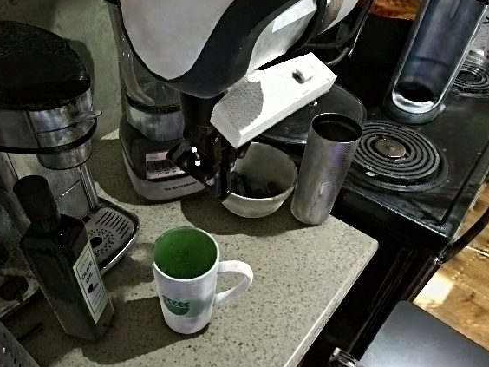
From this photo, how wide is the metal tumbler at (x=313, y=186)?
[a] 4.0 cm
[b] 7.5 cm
b
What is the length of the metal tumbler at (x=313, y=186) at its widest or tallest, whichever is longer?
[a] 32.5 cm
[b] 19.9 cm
b
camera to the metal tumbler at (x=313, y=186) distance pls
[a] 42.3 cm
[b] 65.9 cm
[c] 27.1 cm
b
